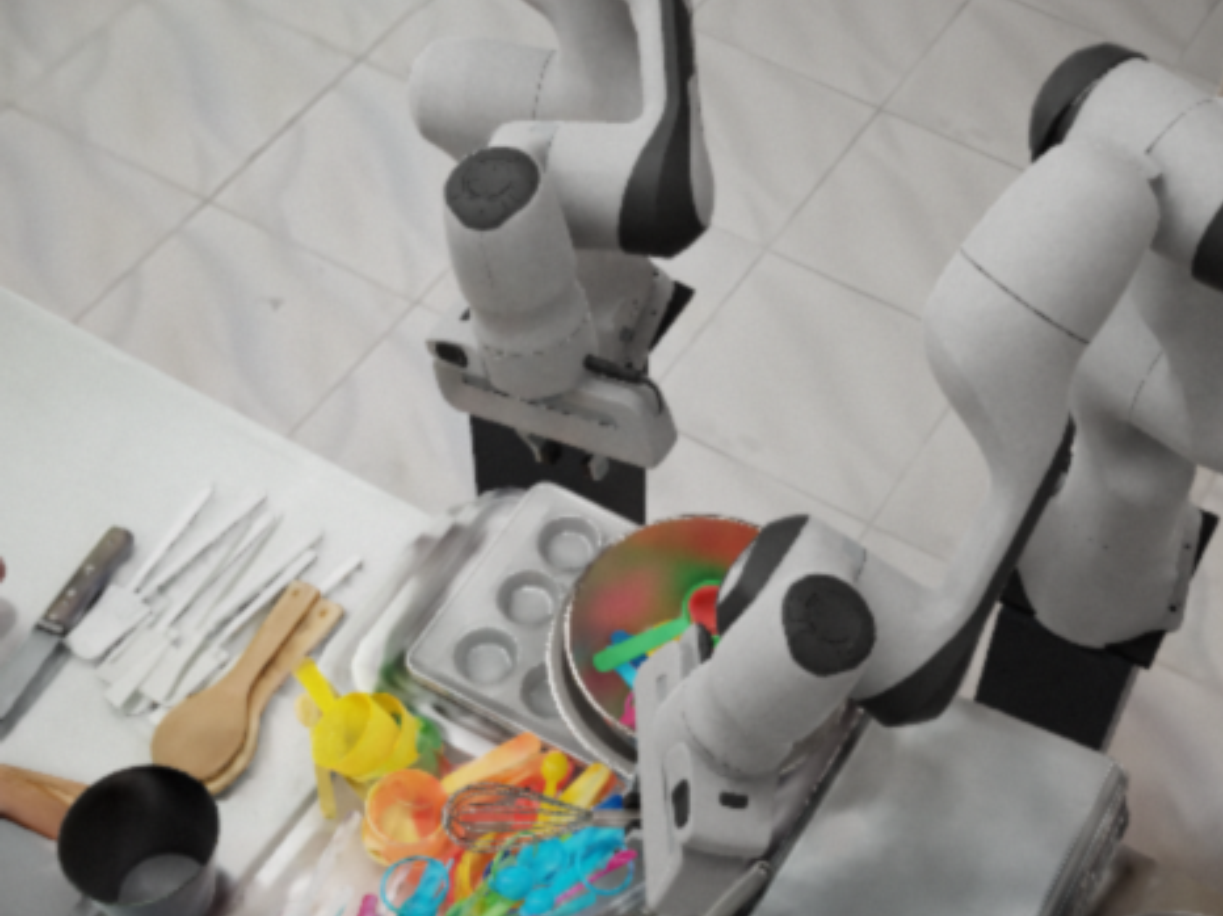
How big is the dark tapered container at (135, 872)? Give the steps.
True span ~ 14.1 cm
Opposite edges: (89, 786), (209, 906)
Span in pixels = sqrt((209 - 89)**2 + (906 - 786)**2) = 170 px
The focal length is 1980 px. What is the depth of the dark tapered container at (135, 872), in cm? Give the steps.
Distance = focal length * true span / span in pixels = 1980 * 14.1 / 170 = 164.2 cm
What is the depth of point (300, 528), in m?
1.92
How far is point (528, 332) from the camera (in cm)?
144.5
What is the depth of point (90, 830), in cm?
162.7
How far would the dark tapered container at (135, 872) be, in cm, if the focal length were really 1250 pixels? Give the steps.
Distance = focal length * true span / span in pixels = 1250 * 14.1 / 170 = 103.7 cm
